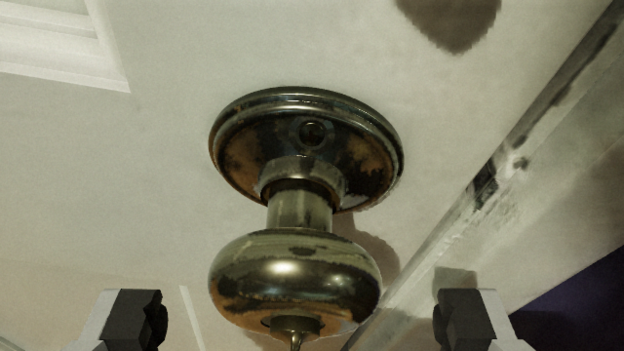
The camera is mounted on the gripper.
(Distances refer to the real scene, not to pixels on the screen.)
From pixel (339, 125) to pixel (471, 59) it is 41 millimeters.
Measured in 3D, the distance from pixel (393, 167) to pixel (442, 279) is 86 millimeters.
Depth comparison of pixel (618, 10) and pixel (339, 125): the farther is pixel (339, 125).
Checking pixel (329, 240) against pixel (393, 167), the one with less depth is pixel (329, 240).
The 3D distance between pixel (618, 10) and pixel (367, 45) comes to 60 millimeters.
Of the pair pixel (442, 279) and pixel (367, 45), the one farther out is pixel (442, 279).
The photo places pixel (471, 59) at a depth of 119 millimeters.
